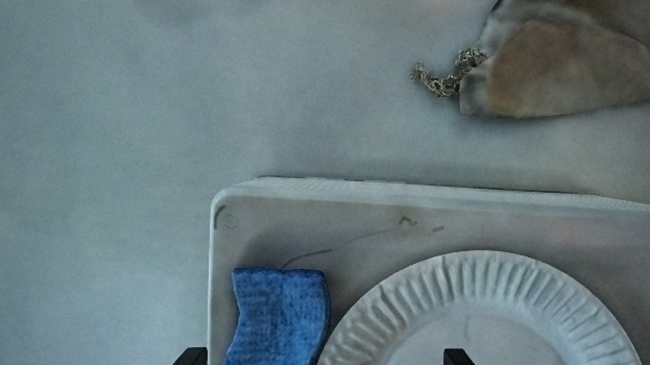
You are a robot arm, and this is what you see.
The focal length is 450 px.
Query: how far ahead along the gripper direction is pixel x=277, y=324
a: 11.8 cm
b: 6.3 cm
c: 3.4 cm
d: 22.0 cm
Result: a
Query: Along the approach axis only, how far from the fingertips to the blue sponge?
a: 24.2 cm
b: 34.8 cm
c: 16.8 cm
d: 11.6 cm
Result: d
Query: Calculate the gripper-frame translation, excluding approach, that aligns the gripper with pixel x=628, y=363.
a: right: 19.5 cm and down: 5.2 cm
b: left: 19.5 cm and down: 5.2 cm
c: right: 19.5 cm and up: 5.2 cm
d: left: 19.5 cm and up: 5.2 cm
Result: a
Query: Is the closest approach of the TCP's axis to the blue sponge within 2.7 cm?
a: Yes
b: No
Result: b
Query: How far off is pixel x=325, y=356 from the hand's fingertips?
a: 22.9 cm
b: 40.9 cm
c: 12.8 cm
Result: c
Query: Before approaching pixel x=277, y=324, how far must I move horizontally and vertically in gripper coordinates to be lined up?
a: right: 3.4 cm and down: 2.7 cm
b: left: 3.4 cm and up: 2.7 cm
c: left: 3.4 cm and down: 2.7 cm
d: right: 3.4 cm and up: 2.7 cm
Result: c
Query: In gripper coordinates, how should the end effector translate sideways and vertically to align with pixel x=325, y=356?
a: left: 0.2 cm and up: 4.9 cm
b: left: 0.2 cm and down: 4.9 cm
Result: b
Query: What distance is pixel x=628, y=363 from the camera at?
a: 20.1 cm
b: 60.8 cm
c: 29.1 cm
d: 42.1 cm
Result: c
